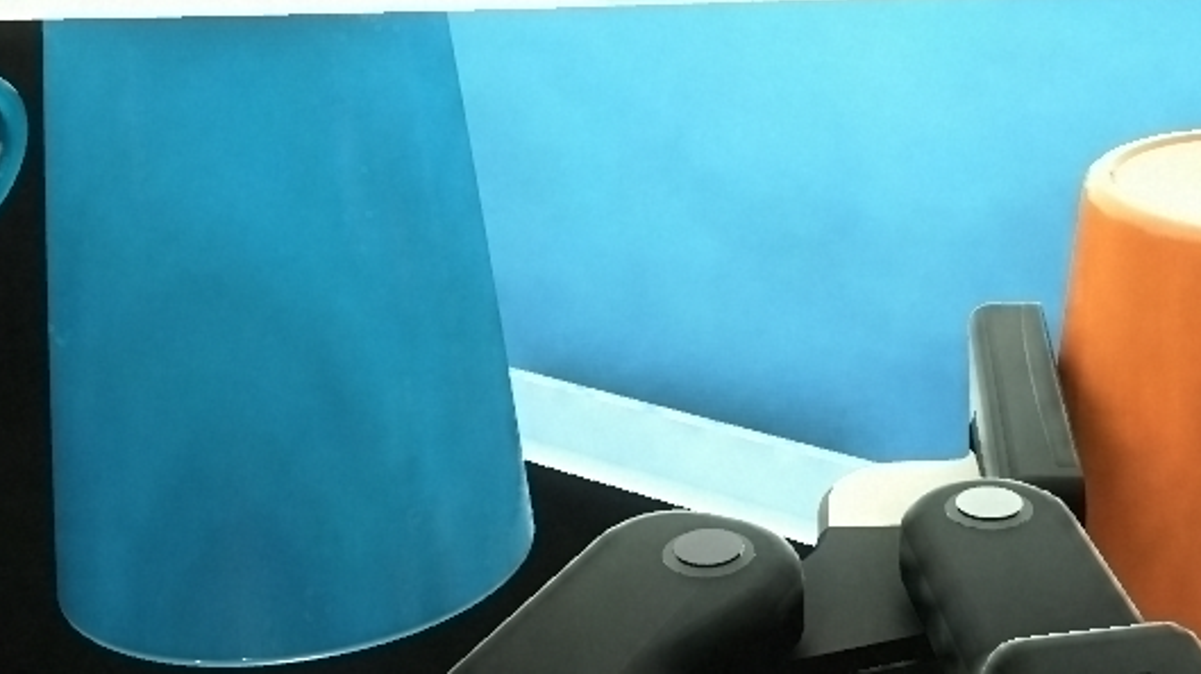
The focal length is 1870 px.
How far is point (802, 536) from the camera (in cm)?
26.2
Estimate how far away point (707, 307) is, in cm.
28.7
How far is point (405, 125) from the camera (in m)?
0.147
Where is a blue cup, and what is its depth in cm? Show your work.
Location: (278, 407)
Edge pixels: (50, 345), (503, 332)
Apparent span = √((503 - 50)² + (345 - 332)²) = 453 px
True span ≈ 3.5 cm
Depth = focal length × true span / apparent span = 1870 × 3.5 / 453 = 14.4 cm
